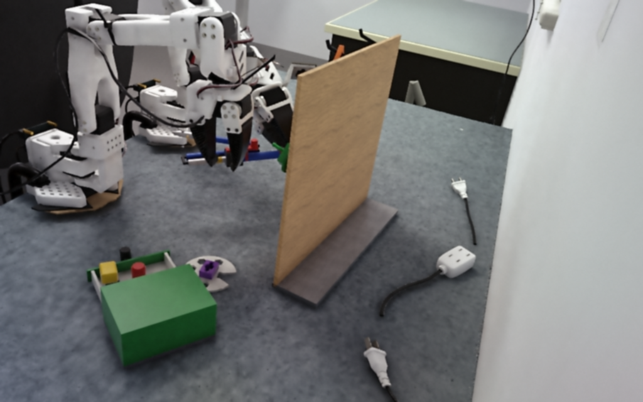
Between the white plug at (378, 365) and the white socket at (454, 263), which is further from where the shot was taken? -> white socket
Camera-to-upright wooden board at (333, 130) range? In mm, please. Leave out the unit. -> 595
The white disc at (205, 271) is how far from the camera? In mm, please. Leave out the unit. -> 605
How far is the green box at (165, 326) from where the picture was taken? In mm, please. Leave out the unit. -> 491
